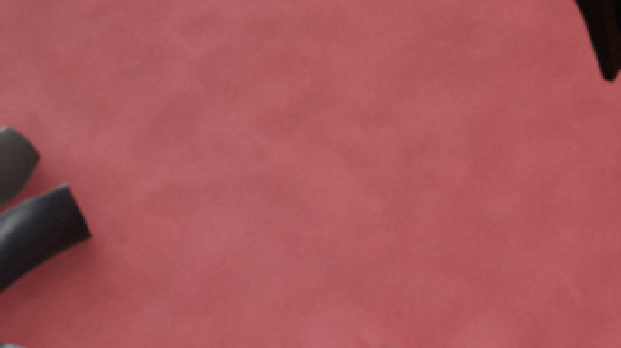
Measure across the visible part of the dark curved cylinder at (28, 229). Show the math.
Actual size ≈ 2.3 cm
Edges: (14, 206), (48, 261)
Size in the image = sqrt((48 - 14)^2 + (261 - 206)^2) = 65 px
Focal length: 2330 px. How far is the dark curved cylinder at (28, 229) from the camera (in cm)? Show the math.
Depth = focal length * actual size / size in the image = 2330 * 2.3 / 65 = 82.4 cm
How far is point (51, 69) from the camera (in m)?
0.903
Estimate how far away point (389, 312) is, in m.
0.821
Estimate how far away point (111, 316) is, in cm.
83.0
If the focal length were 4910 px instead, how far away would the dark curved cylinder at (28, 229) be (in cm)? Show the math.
Depth = focal length * actual size / size in the image = 4910 * 2.3 / 65 = 173.7 cm
